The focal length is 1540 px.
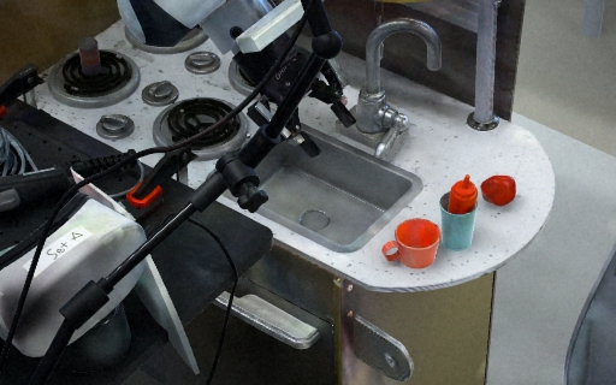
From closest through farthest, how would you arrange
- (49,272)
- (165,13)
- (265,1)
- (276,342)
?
(49,272) → (165,13) → (265,1) → (276,342)

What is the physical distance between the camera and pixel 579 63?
3.216m

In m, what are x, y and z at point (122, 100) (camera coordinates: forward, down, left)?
(2.216, -0.132, 0.268)

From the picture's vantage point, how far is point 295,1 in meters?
1.899

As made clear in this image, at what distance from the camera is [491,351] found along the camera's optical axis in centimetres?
259.5

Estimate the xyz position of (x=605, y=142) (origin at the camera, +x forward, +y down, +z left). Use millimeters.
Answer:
(3015, -98, -583)

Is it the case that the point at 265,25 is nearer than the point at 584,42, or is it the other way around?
the point at 265,25

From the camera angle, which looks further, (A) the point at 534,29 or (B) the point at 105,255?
(A) the point at 534,29

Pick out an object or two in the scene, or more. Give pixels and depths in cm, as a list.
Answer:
- light teal cup (450, 234): 194.4 cm
- tap lever (383, 148): 207.6 cm
- red cup (412, 241): 196.7 cm
- stove knob (116, 126): 215.2 cm

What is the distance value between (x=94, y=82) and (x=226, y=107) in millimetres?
204

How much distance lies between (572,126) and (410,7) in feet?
3.198

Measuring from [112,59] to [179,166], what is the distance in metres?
0.467

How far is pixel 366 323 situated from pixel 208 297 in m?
0.346

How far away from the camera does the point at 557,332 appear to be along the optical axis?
2.627 meters

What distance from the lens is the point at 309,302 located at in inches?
79.40

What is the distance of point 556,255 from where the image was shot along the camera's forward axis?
9.096 ft

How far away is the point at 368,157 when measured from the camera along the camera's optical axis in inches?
83.01

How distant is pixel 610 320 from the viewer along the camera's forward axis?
1.640m
